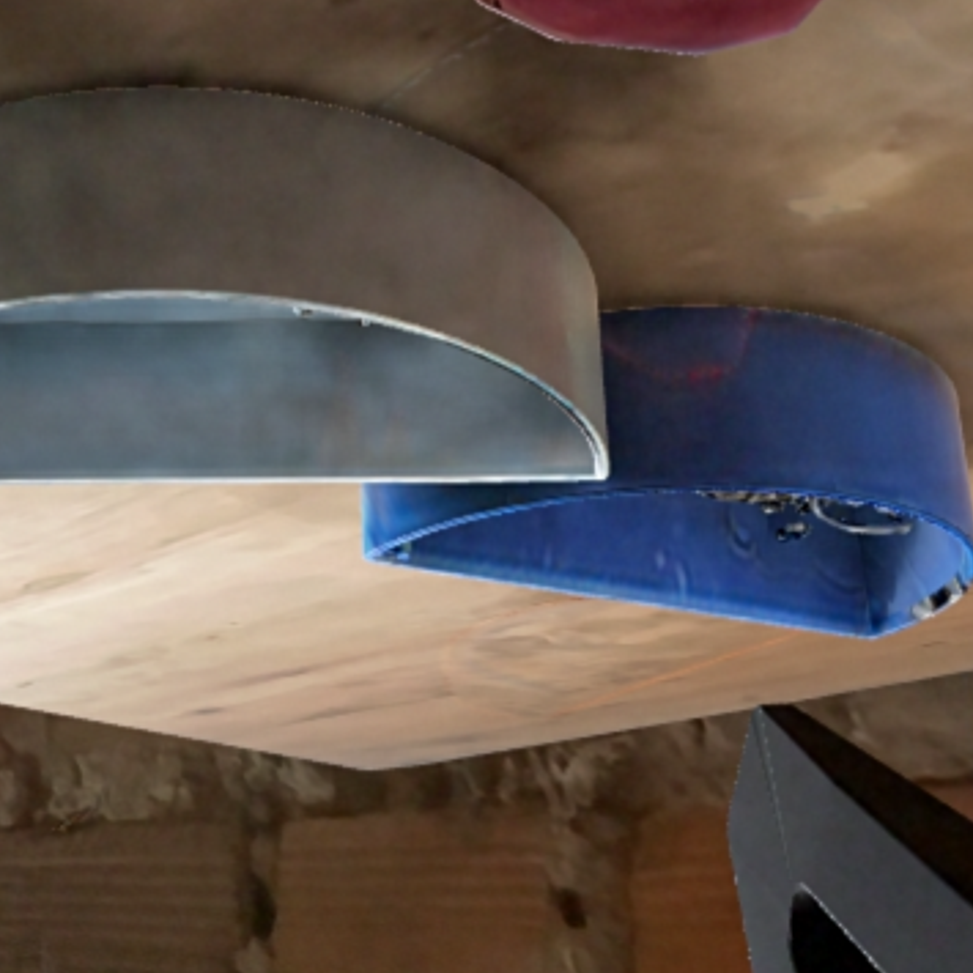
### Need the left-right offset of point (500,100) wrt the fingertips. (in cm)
2.3 cm to the right

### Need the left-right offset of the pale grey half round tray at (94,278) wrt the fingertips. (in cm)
1.6 cm to the left

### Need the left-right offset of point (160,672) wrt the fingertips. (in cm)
3.7 cm to the left

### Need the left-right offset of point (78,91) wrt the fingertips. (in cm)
1.9 cm to the left

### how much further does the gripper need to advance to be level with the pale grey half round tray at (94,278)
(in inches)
1.5 in

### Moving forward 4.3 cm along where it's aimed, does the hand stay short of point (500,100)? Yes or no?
Yes

